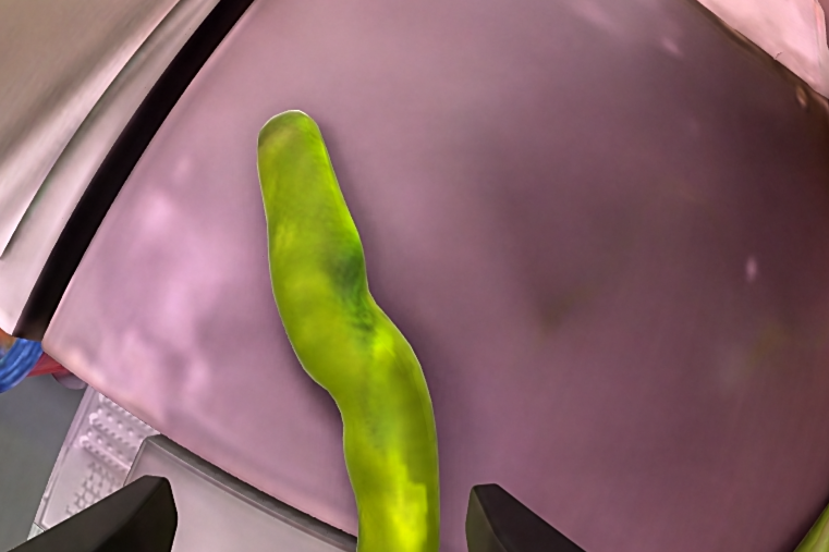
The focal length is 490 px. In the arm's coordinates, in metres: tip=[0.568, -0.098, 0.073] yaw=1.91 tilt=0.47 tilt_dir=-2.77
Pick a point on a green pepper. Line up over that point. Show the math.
Green pepper: at (391, 514)
Spot straight below the gripper: (337, 463)
Gap right in the picture: about 0.014 m
Gap up in the picture: about -0.009 m
Picture right, in the arm's axes = (cos(yaw), sin(yaw)) = (cos(1.91), sin(1.91)) = (-0.333, 0.943)
Picture up, in the arm's axes = (-sin(yaw), cos(yaw)) = (-0.943, -0.333)
Move = gap right * picture right + gap up * picture up = 0.014 * (-0.333, 0.943) + (-0.009) * (-0.943, -0.333) = (0.004, 0.016) m
Goal = tip + move = (0.568, -0.098) + (0.004, 0.016) = (0.572, -0.082) m
Distance to move = sqrt(0.004^2 + 0.016^2) = 0.016 m
Lined up before moving (within 0.02 m)? 0.016 < 0.02, so yes
